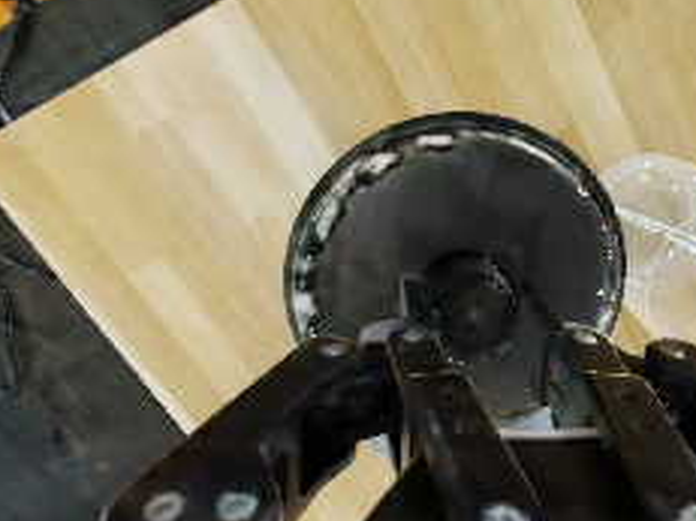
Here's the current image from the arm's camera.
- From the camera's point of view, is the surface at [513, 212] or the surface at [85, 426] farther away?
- the surface at [85, 426]
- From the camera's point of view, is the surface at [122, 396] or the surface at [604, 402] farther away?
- the surface at [122, 396]
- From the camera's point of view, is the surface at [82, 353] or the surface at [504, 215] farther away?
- the surface at [82, 353]
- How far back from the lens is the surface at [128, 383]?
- approximately 1.27 meters
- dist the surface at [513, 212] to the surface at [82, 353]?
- approximately 1.25 meters
